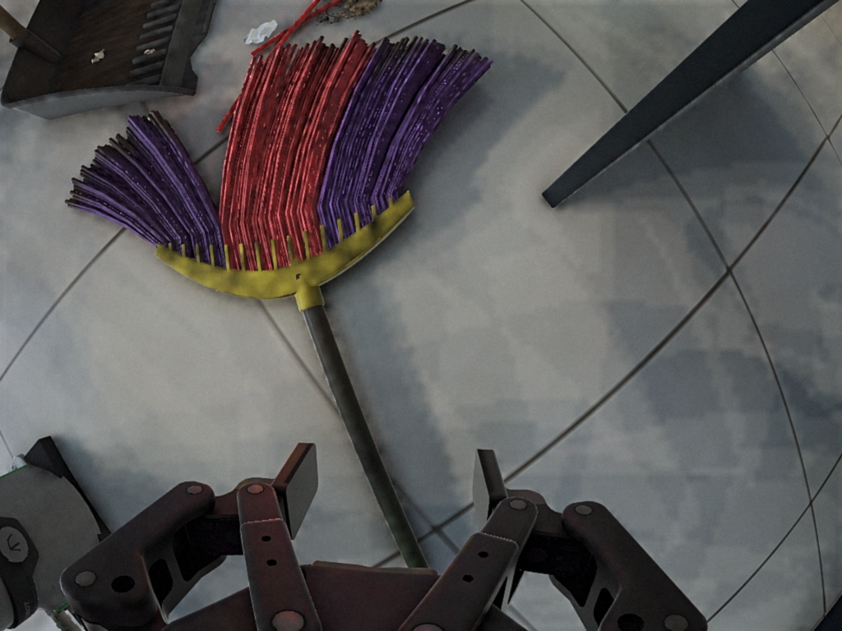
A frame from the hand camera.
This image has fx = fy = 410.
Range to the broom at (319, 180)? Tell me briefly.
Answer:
Approximately 31.2 centimeters.
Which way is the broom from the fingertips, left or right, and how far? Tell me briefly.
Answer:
Best guess: 7.4 centimeters left.
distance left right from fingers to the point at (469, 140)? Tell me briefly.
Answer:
From here, 5.0 centimeters right.
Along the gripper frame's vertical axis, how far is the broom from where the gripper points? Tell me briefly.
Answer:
Roughly 14.8 centimeters up.
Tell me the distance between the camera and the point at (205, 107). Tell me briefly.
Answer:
Looks like 33.0 centimeters.
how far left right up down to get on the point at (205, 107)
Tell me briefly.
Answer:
Translate 20.4 centimeters left and 24.1 centimeters up.
